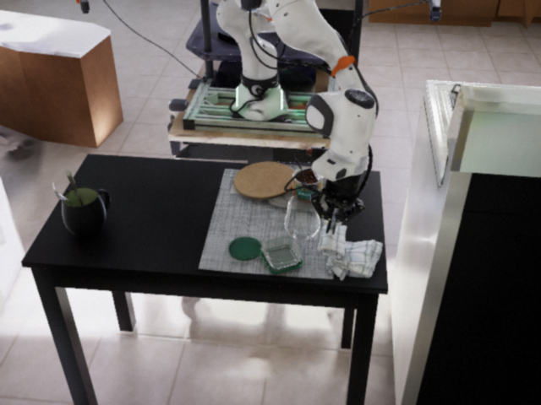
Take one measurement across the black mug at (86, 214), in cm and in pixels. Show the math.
Physical size: about 13.0 cm
Opposite edges: (86, 187), (86, 237)
Size in pixels = 237 - 187 = 50 px
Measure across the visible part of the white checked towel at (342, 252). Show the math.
Physical size: about 15.2 cm
Opposite edges: (319, 243), (375, 267)
Size in pixels = sqrt((375 - 319)^2 + (267 - 243)^2) = 61 px
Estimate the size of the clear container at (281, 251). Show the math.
Physical size: about 9.1 cm
Opposite edges: (264, 256), (299, 247)
Size in pixels = sqrt((299 - 264)^2 + (256 - 247)^2) = 36 px
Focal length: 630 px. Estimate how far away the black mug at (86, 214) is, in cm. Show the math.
Distance = focal length * physical size / size in pixels = 630 * 13.0 / 50 = 163.8 cm
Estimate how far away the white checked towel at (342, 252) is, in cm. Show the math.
Distance = focal length * physical size / size in pixels = 630 * 15.2 / 61 = 157.0 cm
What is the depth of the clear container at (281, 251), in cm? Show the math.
Distance = focal length * physical size / size in pixels = 630 * 9.1 / 36 = 159.2 cm
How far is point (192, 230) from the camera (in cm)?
164.9
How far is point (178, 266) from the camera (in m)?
1.540
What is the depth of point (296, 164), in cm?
288.4
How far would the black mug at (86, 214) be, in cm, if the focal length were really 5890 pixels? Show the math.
Distance = focal length * physical size / size in pixels = 5890 * 13.0 / 50 = 1531.4 cm
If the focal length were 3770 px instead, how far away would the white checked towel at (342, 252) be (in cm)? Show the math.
Distance = focal length * physical size / size in pixels = 3770 * 15.2 / 61 = 939.4 cm
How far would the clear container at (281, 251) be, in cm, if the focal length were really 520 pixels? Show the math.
Distance = focal length * physical size / size in pixels = 520 * 9.1 / 36 = 131.4 cm
